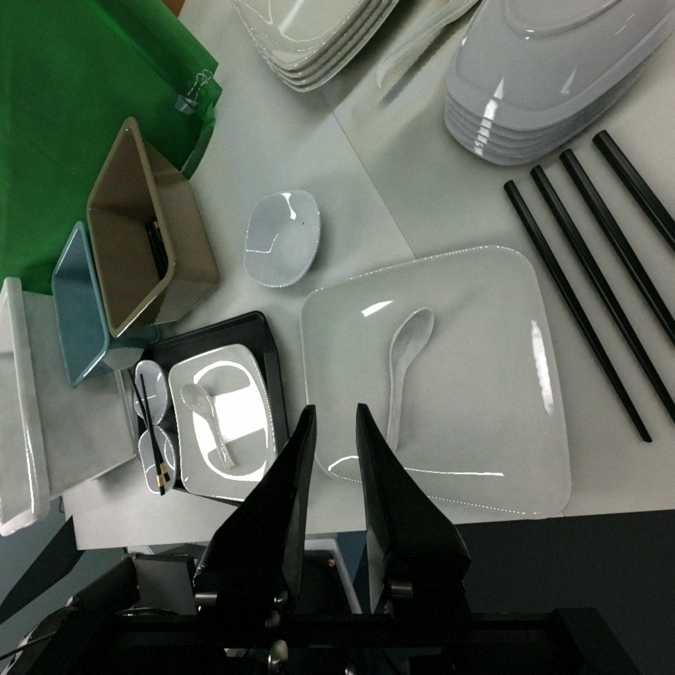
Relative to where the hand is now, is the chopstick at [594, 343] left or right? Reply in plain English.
Right, that's it.
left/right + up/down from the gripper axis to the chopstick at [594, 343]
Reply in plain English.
The gripper should go 8.2 inches to the right and 0.8 inches up.
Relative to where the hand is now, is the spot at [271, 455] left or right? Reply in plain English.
Left, that's it.
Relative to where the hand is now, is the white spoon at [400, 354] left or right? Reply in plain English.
Right, that's it.
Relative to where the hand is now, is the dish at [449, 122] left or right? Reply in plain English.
Right, that's it.
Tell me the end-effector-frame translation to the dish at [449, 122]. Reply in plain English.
The hand-frame displacement from the fingertips to the dish at [449, 122] is 4.4 inches to the right, 7.7 inches up and 7.3 inches forward.
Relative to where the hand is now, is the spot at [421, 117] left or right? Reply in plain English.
Right, that's it.
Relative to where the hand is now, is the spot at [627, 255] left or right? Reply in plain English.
Right, that's it.
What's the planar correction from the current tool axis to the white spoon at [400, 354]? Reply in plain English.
To center the white spoon at [400, 354] on the tool axis, the gripper moves 2.7 inches to the right and 0.6 inches down.
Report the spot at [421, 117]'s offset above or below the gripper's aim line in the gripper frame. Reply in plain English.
For the arm to point straight at the spot at [421, 117], its up/down shift in gripper coordinates is 8.4 inches up.
